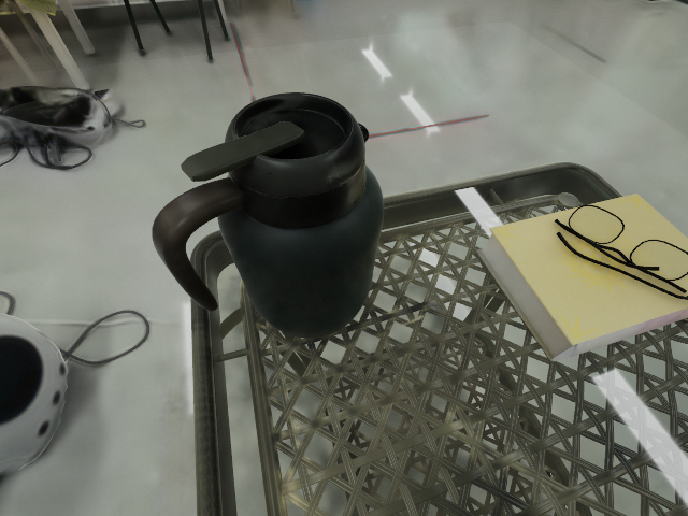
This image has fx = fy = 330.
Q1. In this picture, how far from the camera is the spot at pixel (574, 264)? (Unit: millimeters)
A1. The depth is 370 mm.

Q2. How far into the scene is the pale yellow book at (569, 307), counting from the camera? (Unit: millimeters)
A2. I'd say 339 mm.

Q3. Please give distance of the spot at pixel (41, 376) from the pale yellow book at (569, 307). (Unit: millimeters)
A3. Around 1080 mm, point to point.

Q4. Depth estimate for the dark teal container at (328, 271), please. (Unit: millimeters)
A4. Somewhere near 244 mm.

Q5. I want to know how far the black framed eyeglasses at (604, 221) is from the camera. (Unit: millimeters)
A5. Its depth is about 370 mm.

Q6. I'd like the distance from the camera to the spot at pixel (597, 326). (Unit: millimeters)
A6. Close to 328 mm.

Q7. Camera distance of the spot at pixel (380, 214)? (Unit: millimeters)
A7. The camera is 259 mm from the spot at pixel (380, 214).

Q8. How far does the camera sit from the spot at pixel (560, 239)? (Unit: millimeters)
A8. Maybe 374 mm.

